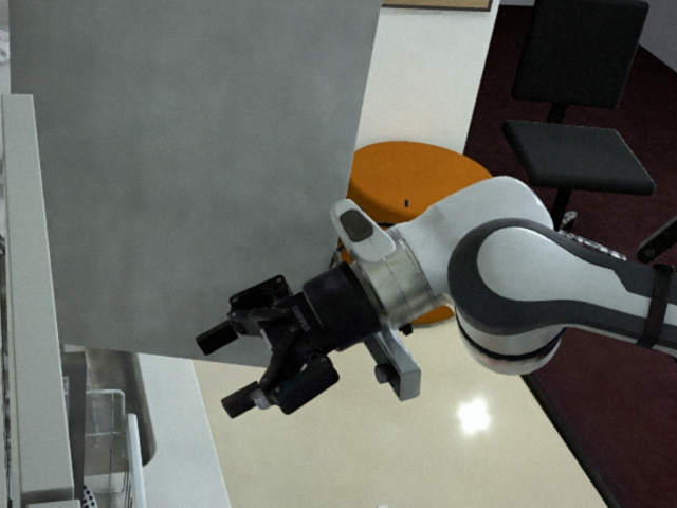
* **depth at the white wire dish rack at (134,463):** 1.4 m
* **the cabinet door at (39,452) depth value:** 0.4 m
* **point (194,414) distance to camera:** 1.7 m
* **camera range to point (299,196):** 1.0 m
